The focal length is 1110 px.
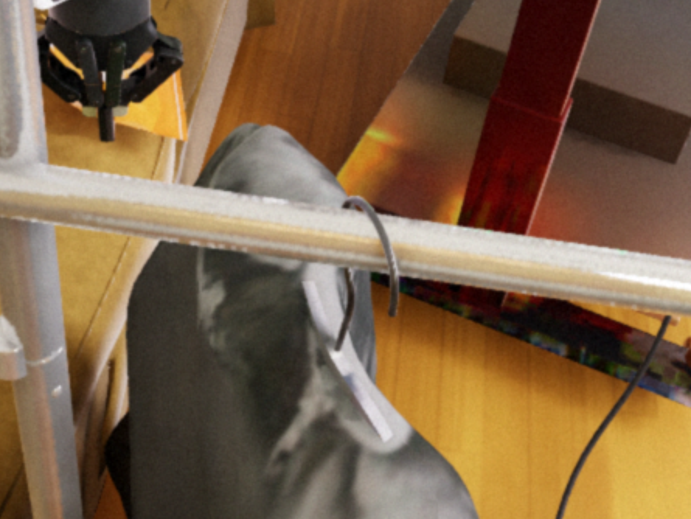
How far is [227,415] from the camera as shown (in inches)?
19.21

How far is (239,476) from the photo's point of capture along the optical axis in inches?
18.79

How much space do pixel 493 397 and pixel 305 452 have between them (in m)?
0.98

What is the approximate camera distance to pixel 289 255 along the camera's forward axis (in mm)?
390

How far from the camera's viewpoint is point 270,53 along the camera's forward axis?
73.00 inches

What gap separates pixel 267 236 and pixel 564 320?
108.3cm

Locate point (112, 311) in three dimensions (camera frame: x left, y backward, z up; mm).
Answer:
(187, -900, -42)

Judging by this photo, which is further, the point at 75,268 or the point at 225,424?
the point at 75,268

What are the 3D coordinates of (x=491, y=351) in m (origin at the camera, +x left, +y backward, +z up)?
(-0.193, -1.469, -0.122)

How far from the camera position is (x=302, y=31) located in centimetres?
190.7

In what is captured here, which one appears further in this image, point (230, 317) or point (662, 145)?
point (662, 145)

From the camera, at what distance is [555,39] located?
112.9 centimetres

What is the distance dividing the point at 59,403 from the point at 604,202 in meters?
1.13

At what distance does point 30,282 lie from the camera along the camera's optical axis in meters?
0.43

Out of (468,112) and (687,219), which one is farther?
(468,112)

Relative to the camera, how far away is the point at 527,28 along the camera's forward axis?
1134 mm

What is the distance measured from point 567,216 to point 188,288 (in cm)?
93.2
